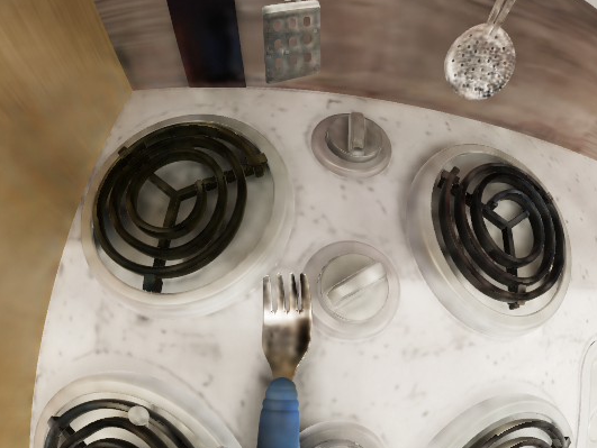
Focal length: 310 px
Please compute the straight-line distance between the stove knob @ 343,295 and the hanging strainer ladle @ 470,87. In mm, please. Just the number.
137
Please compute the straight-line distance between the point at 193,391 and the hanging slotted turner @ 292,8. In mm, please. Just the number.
191
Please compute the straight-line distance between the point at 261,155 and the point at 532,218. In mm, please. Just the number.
179
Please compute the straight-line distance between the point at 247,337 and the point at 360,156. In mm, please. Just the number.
121
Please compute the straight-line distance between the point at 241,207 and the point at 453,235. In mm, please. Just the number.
113
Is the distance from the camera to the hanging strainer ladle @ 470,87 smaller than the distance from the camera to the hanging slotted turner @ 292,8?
nope
